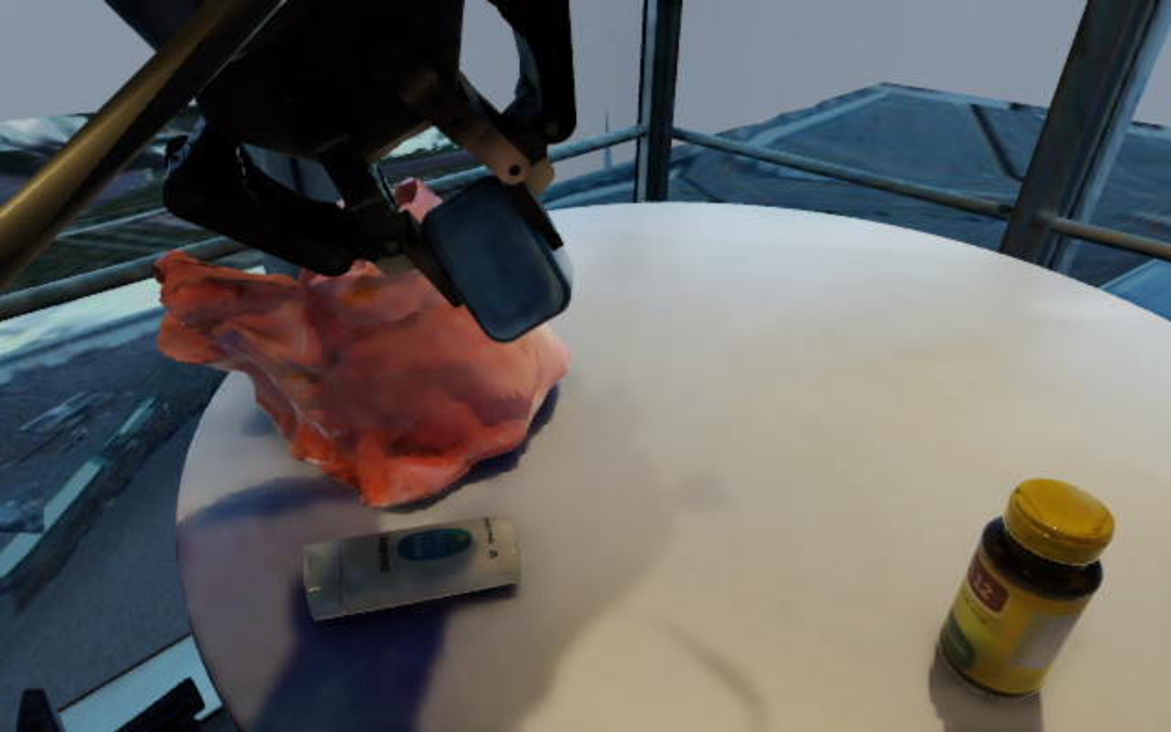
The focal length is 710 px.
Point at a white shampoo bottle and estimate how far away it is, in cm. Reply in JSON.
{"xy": [452, 559], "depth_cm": 39.1}
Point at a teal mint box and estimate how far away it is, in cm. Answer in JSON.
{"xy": [527, 271], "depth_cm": 26.5}
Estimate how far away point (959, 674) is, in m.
0.360
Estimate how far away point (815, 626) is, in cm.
39.0
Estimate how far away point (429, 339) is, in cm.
44.4
